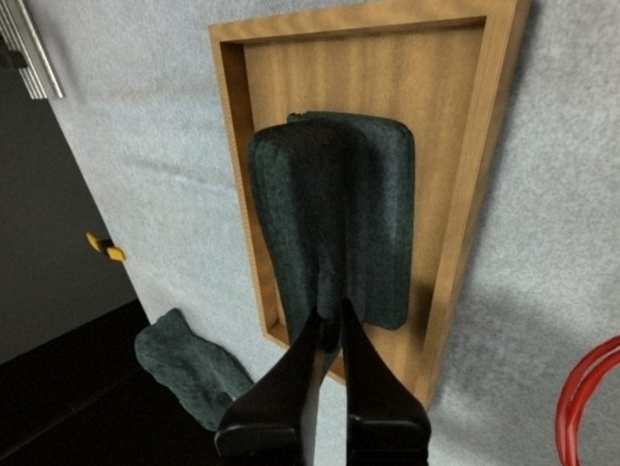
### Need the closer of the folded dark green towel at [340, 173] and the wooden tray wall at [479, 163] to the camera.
wooden tray wall

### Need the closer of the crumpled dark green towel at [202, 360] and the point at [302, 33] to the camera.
point at [302, 33]

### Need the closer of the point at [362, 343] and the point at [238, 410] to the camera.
point at [238, 410]

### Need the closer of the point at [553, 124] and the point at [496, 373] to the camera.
point at [553, 124]

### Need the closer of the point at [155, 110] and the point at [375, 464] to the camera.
point at [375, 464]

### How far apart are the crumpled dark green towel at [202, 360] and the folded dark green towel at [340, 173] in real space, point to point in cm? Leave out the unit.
42.2

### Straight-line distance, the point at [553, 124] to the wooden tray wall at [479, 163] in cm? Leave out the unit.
3.5

